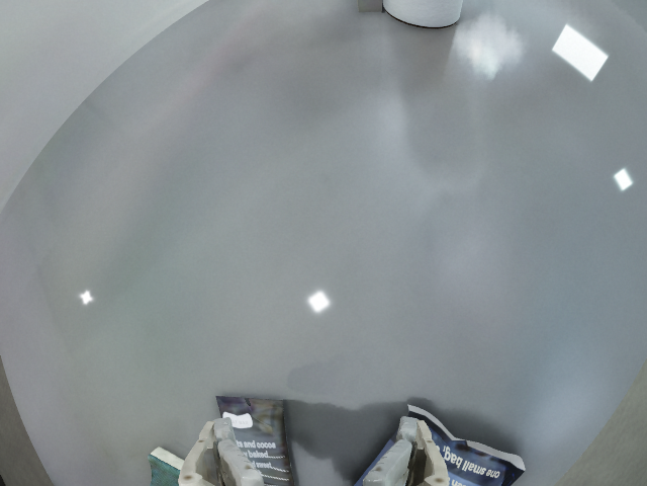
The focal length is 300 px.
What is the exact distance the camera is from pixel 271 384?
9.96 inches

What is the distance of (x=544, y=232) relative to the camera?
0.253 metres

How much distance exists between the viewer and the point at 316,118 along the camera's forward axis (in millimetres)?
317

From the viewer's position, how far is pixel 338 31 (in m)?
0.355

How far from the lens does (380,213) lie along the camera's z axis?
28.0 cm

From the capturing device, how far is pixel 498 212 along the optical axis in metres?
0.265

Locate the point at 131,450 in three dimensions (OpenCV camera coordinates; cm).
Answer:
(-22.8, 24.6, 24.7)

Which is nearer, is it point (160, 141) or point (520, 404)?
point (520, 404)

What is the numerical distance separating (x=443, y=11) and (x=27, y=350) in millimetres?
815

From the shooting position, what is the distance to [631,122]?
26.6 centimetres

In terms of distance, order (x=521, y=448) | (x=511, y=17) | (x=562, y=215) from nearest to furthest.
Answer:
1. (x=521, y=448)
2. (x=562, y=215)
3. (x=511, y=17)

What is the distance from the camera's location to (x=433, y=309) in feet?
0.827

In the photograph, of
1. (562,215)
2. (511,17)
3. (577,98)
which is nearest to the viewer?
(562,215)

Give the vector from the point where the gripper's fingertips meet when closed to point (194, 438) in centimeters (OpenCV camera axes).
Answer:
(-12.8, 8.0, 7.7)

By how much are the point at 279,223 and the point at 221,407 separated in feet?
0.614

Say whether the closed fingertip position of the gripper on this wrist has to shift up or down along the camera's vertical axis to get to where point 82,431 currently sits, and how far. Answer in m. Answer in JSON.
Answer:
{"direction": "down", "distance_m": 0.134}

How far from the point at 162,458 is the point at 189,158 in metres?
0.340

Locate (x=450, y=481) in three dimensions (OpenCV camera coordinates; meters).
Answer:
(0.108, 0.203, 0.184)

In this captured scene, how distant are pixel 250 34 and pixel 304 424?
0.513 m

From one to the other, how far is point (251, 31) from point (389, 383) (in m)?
0.502

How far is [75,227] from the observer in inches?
13.13

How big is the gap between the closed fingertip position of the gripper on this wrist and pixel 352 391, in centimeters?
8.1

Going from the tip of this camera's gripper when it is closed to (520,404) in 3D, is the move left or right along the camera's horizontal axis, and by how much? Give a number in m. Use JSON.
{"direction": "right", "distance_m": 0.193}

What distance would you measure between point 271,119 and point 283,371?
26.8 cm

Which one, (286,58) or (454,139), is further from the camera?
(286,58)

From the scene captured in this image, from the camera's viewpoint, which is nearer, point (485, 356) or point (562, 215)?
point (485, 356)

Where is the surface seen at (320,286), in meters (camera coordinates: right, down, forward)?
(-0.002, 0.039, 0.271)
